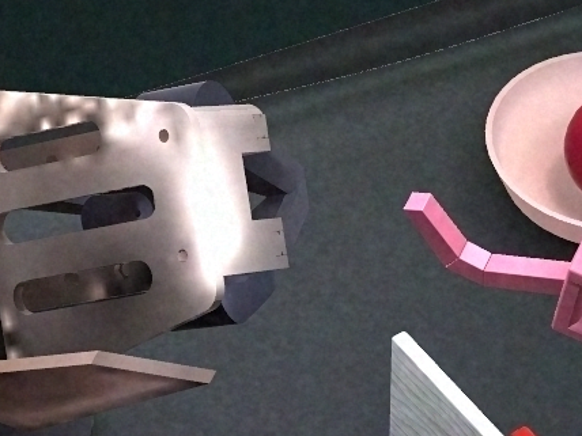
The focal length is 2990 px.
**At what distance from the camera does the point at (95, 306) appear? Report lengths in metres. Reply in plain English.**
It's roughly 0.620 meters from the lens.

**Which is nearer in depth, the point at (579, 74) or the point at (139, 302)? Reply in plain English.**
It looks like the point at (139, 302) is nearer.

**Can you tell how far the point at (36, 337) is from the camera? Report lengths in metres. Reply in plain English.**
Depth: 0.631 meters.

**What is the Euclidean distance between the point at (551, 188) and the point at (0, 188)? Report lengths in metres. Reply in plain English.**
Straight line: 0.592 meters.

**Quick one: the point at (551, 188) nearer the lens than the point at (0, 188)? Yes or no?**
no

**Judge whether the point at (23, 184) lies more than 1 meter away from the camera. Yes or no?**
no

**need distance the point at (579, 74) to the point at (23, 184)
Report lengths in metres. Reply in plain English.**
Around 0.616 meters.

